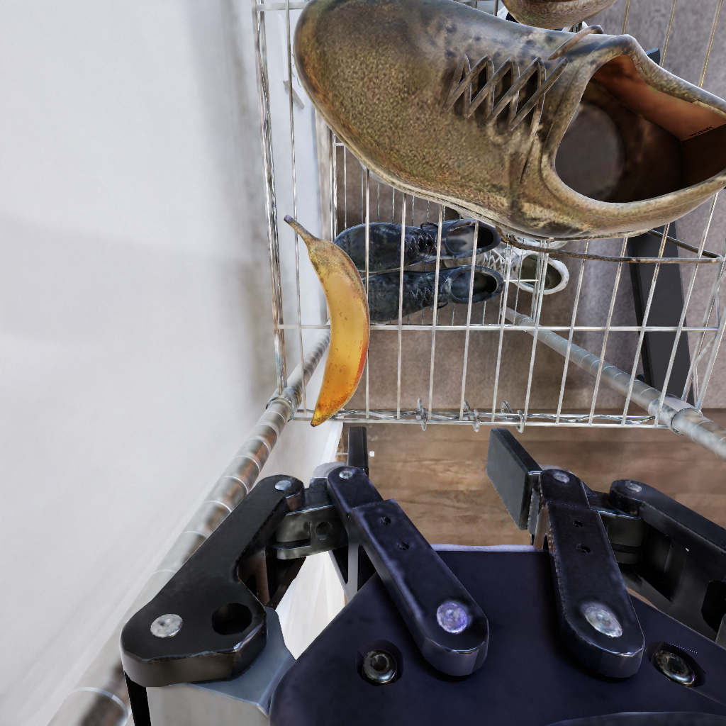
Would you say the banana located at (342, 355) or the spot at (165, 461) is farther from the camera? the banana located at (342, 355)
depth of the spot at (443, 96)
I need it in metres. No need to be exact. around 0.23 m
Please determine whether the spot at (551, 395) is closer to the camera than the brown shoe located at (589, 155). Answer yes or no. no
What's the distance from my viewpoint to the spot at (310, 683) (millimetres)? around 62 mm
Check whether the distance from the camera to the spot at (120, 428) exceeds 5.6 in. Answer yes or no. yes
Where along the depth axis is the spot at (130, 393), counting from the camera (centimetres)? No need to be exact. around 22 cm
